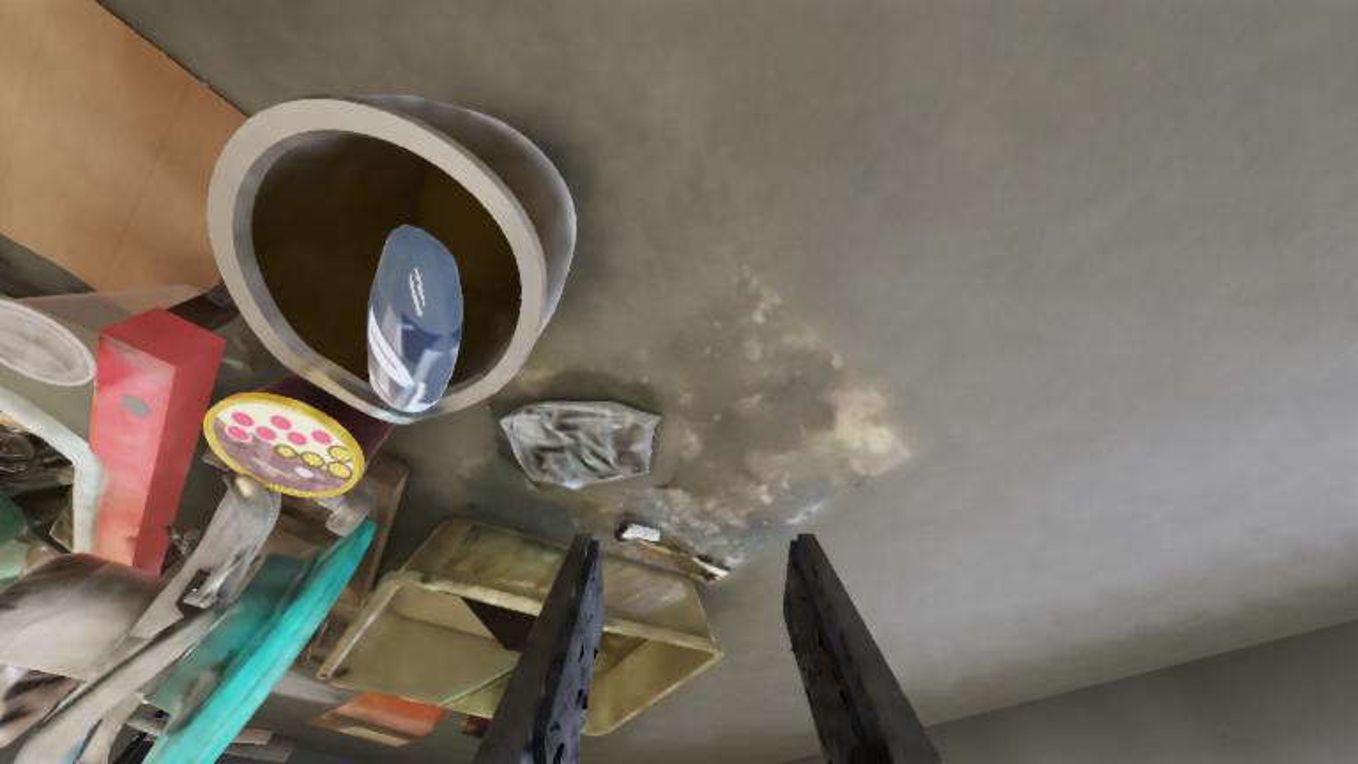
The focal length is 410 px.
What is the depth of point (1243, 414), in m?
0.715
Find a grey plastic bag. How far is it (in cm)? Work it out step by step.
Position in the image: (609, 439)
Edges: (511, 445), (650, 445)
Size in pixels = 650 - 511 = 139 px
Physical size ≈ 23.4 cm
Depth = focal length × physical size / size in pixels = 410 × 23.4 / 139 = 69.0 cm
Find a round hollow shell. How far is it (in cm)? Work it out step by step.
Position in the image: (329, 214)
Edges: (313, 381), (451, 104)
Size in pixels = √((451 - 313)² + (381 - 104)²) = 309 px
Physical size ≈ 28.2 cm
Depth = focal length × physical size / size in pixels = 410 × 28.2 / 309 = 37.4 cm
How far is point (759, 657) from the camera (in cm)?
121.7
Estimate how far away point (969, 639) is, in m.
1.174
